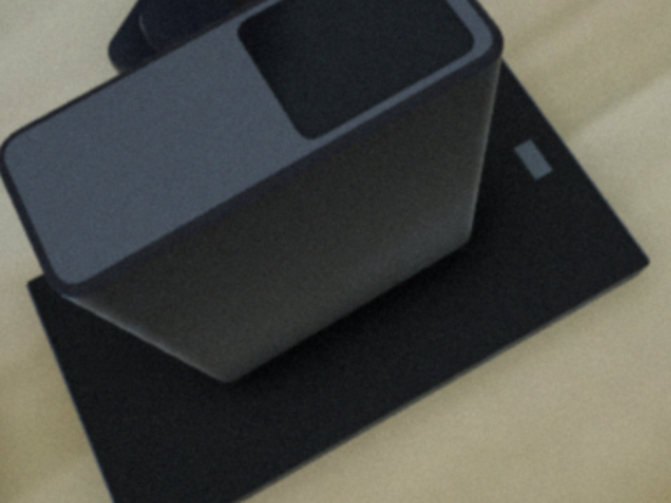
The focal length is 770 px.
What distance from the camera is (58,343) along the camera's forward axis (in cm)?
23.1

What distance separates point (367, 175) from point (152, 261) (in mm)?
42

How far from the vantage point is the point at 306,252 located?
15.9 centimetres

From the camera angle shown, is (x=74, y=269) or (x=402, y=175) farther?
(x=402, y=175)

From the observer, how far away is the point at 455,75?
4.98 inches

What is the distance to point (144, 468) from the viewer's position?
217 millimetres

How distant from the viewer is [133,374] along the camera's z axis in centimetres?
22.5

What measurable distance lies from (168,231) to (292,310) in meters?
0.070

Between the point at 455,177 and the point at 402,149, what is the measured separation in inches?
1.26

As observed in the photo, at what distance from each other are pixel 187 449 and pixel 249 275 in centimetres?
8.5

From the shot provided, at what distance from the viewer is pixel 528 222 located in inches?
8.88

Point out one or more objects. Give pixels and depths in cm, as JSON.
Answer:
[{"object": "dark grey power bank", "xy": [324, 213], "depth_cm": 14.6}]

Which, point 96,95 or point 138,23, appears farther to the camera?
point 138,23

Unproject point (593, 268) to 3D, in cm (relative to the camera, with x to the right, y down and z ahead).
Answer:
(7.4, 0.5, 21.9)

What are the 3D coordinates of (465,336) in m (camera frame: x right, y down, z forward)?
(0.037, 0.024, 0.218)

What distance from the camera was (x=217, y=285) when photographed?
0.489ft

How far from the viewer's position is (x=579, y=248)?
0.727ft
